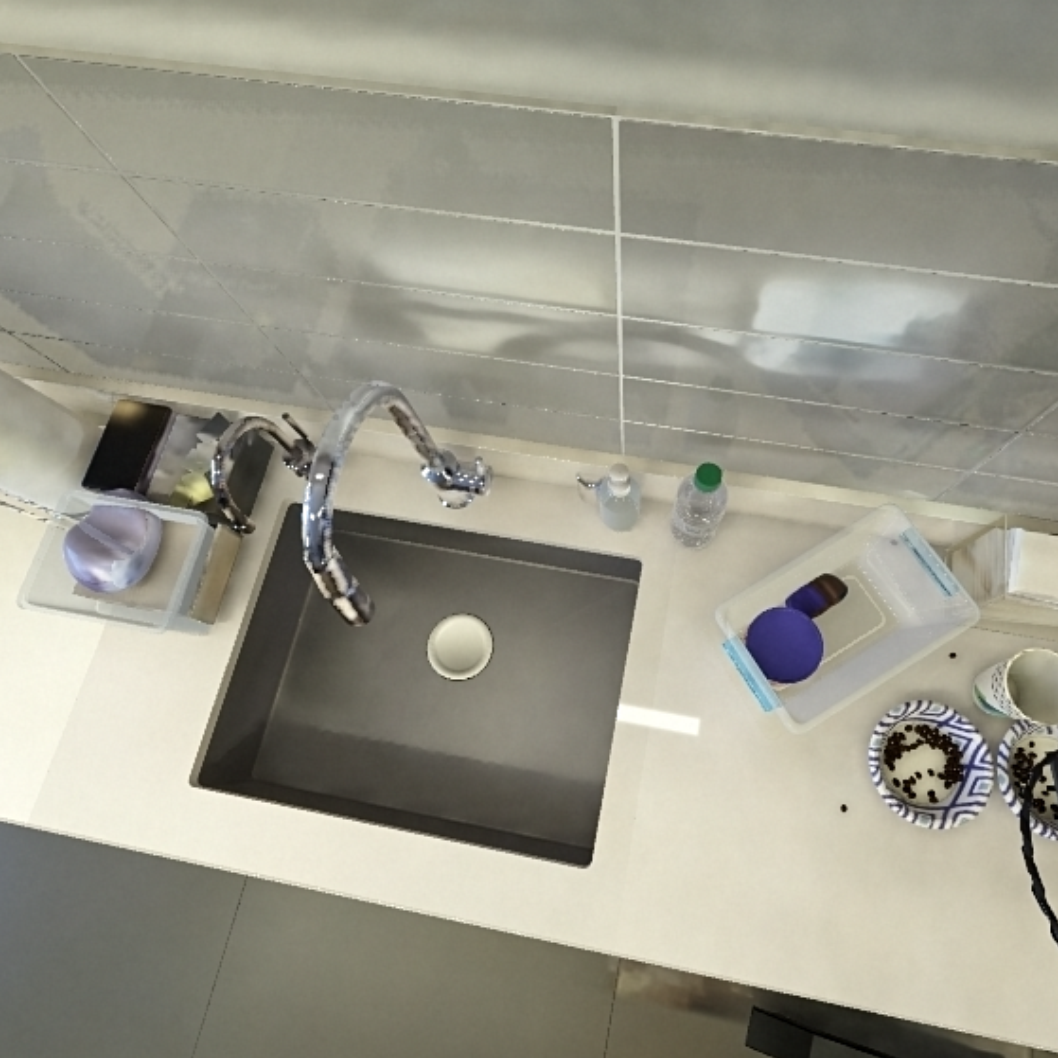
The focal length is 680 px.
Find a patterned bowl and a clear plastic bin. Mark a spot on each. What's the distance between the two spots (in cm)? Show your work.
Patterned bowl: pixel (949, 816), depth ≈ 81.6 cm
Clear plastic bin: pixel (898, 589), depth ≈ 89.0 cm
Gap in the image plane ≈ 27.0 cm
Depth gap = 89.0 − 81.6 = 7.4 cm
Straight-line distance = √(gap in the image plane² + depth gap²) = √(27.0² + 7.4²) = 28.0 cm
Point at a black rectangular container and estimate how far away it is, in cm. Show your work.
Position in the image: (129, 421)
Edges: (112, 490), (147, 403)
Span in the image = √((147 − 112)² + (490 − 403)²) = 94 px
True span ≈ 13.2 cm
Depth = focal length × true span / span in the image = 680 × 13.2 / 94 = 95.5 cm
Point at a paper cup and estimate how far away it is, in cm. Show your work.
Position in the image: (1049, 703)
Edges: (1020, 718), (1036, 647)
Span in the image = √((1036 − 1020)² + (718 − 647)²) = 73 px
True span ≈ 8.9 cm
Depth = focal length × true span / span in the image = 680 × 8.9 / 73 = 82.9 cm
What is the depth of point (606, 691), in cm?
106.2
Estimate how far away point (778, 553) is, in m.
0.95
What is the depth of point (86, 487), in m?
0.92
